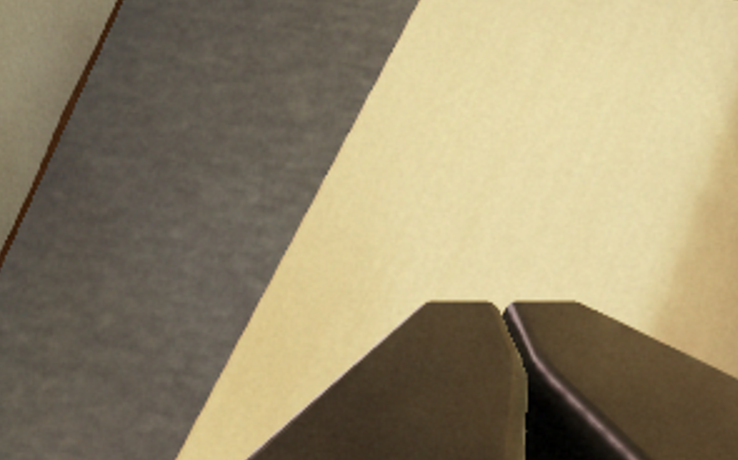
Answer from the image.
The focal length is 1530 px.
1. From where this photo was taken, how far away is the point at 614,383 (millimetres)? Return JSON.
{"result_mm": 64}
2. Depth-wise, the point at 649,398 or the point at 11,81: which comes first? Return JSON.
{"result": "point at 649,398"}
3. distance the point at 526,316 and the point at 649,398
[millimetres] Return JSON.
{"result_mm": 16}
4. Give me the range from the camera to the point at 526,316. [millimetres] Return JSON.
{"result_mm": 77}
